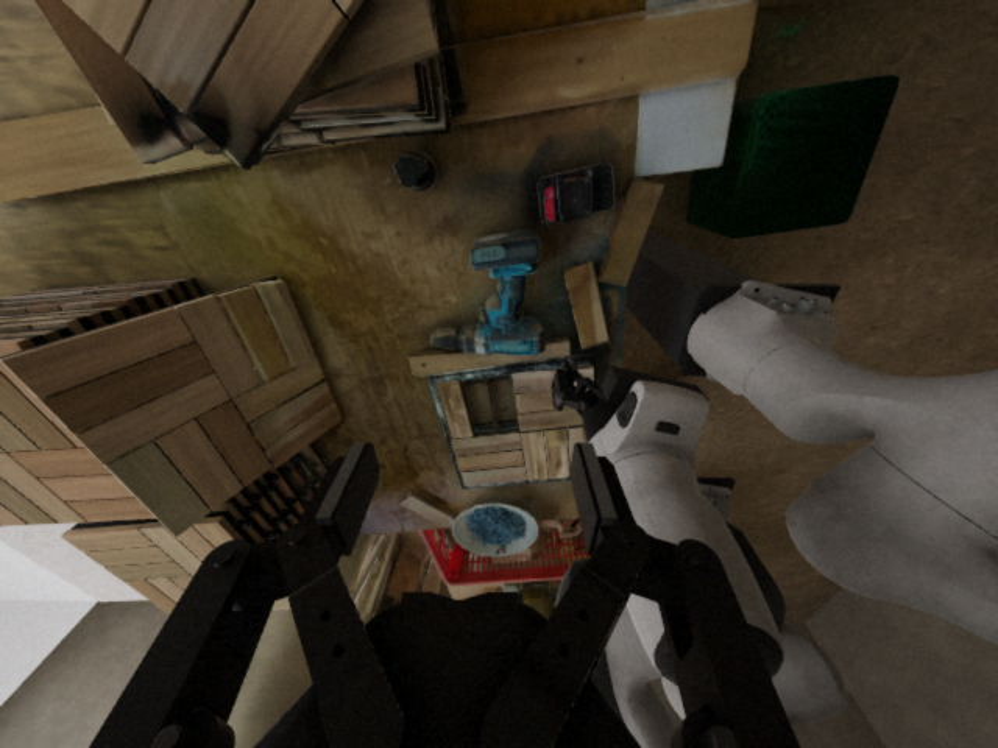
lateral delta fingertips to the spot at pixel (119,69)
Left by 11.9 inches

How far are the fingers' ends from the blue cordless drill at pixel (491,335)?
15.9 inches

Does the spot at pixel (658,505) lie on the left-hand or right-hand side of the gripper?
Right

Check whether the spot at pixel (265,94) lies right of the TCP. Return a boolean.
False

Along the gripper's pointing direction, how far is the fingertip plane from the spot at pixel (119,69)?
10.2 inches

